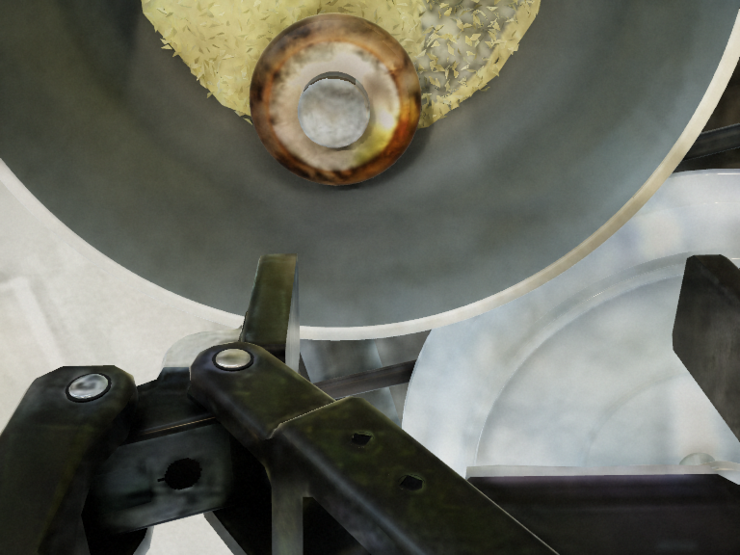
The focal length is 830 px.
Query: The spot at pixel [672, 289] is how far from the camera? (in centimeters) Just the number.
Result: 31.2
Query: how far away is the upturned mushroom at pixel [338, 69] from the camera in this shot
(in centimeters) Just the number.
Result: 27.2
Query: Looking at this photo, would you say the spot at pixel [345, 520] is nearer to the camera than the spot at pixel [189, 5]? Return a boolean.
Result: true
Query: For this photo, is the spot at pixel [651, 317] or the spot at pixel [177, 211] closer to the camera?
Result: spot at pixel [177, 211]
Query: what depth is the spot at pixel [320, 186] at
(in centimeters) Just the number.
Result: 30.8
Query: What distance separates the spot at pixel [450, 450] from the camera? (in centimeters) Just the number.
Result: 34.9
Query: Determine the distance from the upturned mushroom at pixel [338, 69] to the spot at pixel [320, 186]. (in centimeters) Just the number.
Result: 5.0
